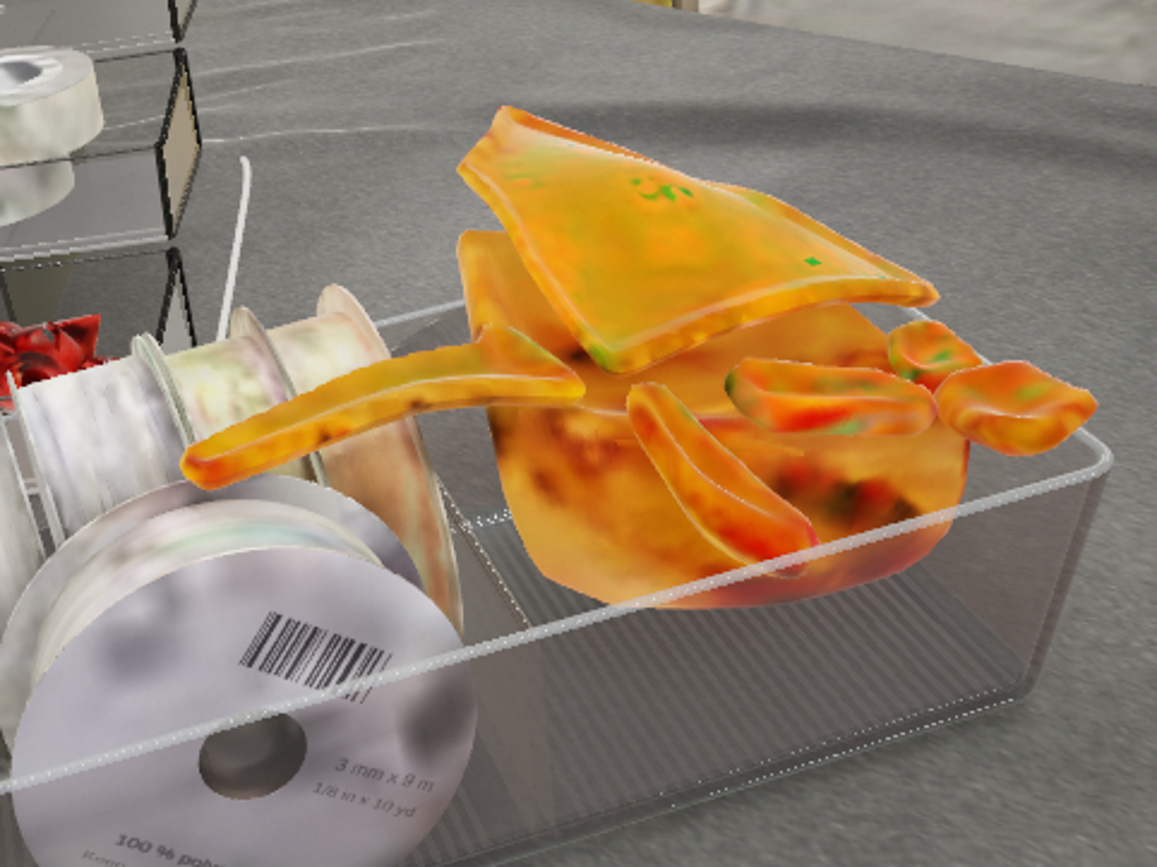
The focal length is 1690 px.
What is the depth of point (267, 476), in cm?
29.3
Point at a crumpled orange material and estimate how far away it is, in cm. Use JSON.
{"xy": [730, 443], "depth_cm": 31.2}
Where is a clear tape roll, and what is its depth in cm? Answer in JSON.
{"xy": [34, 97], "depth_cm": 49.6}
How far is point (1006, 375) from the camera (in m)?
0.316
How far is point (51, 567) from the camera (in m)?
0.289
